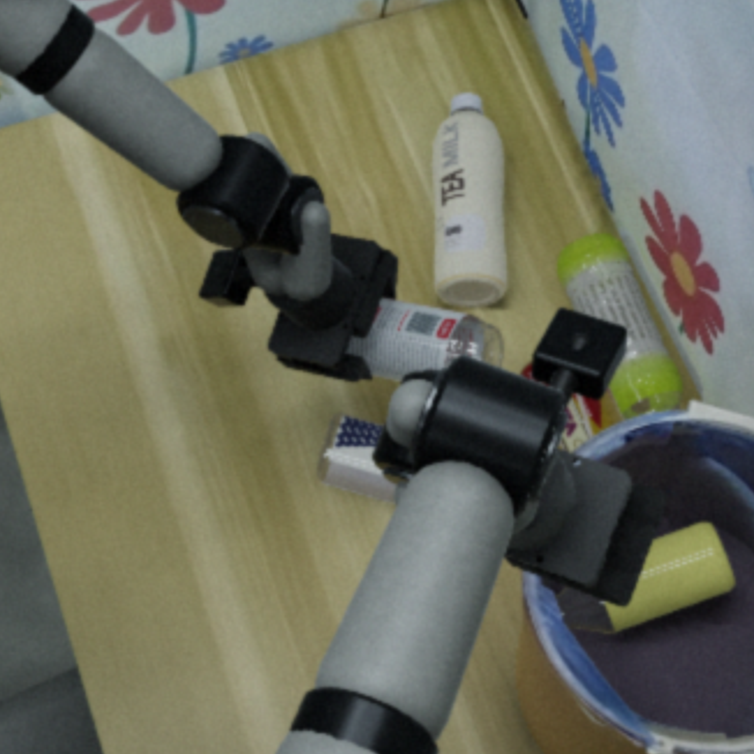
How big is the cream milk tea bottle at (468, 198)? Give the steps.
Actual size ≈ 18.9 cm
Opposite edges: (466, 109), (471, 307)
Apparent size = sqrt((471 - 466)^2 + (307 - 109)^2) = 198 px
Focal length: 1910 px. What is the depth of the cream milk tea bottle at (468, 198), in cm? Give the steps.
Distance from the camera = focal length * actual size / apparent size = 1910 * 18.9 / 198 = 182.3 cm
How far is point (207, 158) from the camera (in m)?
1.294
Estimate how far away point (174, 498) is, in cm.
167.5
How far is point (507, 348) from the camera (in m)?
1.734
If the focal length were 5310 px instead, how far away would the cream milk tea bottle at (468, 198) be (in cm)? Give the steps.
Distance from the camera = focal length * actual size / apparent size = 5310 * 18.9 / 198 = 506.9 cm
